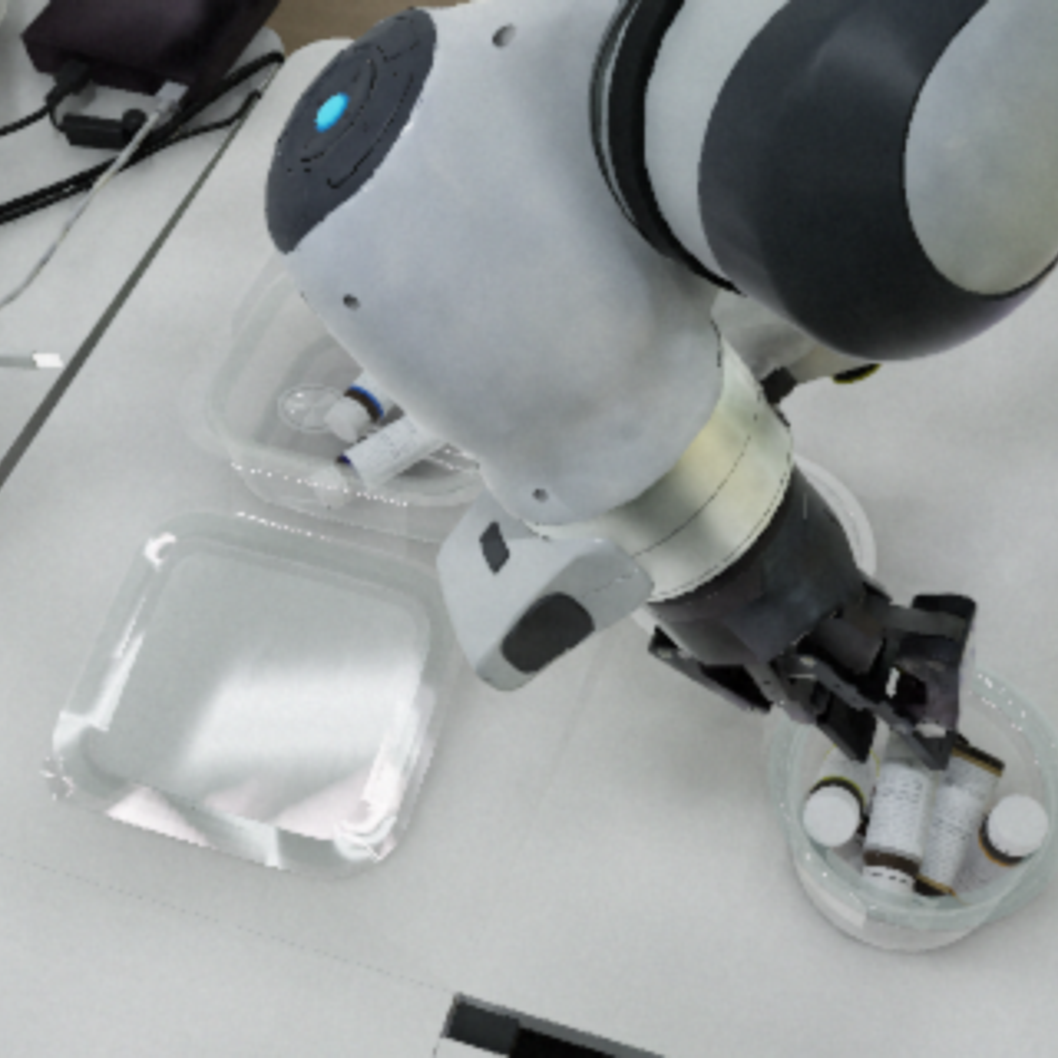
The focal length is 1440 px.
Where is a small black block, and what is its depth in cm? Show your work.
Position in the image: (120, 137)
Edge pixels: (63, 134), (138, 129)
Span in the image = sqrt((138 - 63)**2 + (134 - 129)**2) = 75 px
Physical span ~ 5.1 cm
Depth = focal length * physical span / span in the image = 1440 * 5.1 / 75 = 97.9 cm
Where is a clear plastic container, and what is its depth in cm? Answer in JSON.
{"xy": [920, 920], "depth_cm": 55.2}
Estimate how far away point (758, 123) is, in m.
0.33
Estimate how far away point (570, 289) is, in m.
0.38
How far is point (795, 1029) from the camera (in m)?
0.60
